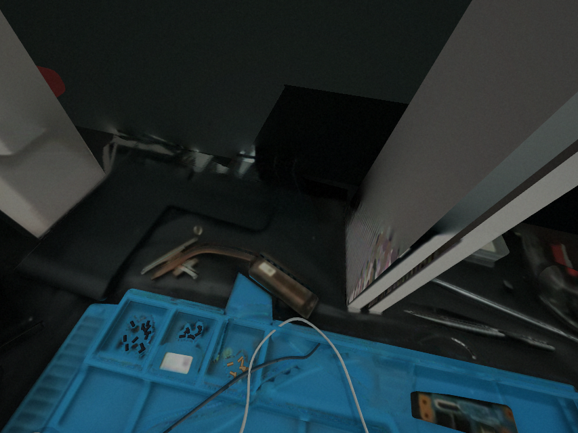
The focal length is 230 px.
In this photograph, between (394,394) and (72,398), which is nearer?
(72,398)

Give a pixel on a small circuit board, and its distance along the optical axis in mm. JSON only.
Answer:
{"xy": [433, 413], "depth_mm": 170}

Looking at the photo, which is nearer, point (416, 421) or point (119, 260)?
point (416, 421)

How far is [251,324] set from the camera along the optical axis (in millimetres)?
185

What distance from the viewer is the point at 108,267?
0.199 meters

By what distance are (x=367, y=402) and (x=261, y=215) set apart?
0.189 meters

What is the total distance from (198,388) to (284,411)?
0.061m

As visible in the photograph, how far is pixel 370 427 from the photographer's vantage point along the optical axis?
0.529ft

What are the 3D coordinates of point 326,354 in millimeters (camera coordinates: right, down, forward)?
(29, 113, 185)

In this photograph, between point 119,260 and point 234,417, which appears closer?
point 234,417

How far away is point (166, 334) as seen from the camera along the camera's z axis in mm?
174

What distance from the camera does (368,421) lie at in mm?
163

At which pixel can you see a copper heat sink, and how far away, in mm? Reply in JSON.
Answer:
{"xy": [288, 295], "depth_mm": 203}

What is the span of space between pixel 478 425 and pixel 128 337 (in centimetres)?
26.2

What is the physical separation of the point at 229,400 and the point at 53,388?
0.115 meters

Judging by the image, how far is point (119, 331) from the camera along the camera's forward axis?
17.2 centimetres

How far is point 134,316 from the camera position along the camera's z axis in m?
0.179

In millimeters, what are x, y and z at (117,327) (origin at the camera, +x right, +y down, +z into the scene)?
(-133, 87, 173)

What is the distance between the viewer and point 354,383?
176mm
